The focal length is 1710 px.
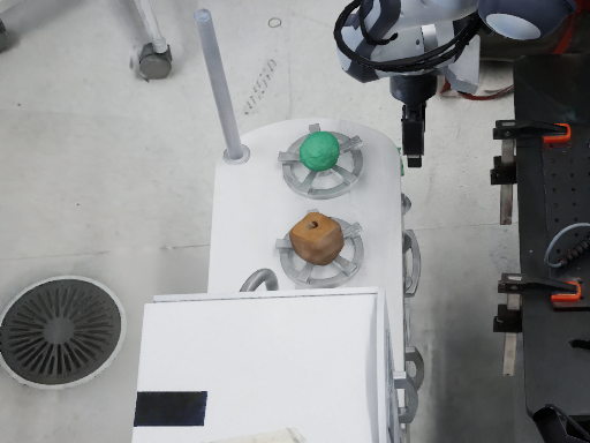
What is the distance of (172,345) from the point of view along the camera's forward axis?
2.156 meters

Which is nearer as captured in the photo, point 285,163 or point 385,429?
point 385,429

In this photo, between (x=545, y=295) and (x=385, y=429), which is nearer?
(x=385, y=429)

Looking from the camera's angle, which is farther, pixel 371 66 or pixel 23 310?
pixel 23 310

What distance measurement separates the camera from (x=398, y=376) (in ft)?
7.476

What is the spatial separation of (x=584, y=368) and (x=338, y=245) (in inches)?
20.58

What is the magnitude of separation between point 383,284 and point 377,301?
19.90 inches

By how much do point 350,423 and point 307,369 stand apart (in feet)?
0.311

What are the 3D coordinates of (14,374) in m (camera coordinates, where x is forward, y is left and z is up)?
(3.130, 0.513, -0.279)

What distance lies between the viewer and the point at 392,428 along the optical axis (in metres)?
2.113

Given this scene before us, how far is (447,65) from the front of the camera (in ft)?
8.081

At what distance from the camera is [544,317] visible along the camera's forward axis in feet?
7.441

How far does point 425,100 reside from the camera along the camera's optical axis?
2644 mm

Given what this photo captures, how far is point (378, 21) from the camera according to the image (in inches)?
90.05

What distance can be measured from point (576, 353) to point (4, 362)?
128.8 centimetres

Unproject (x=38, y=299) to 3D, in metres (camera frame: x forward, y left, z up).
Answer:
(3.218, 0.482, -0.146)

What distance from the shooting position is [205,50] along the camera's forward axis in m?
2.554
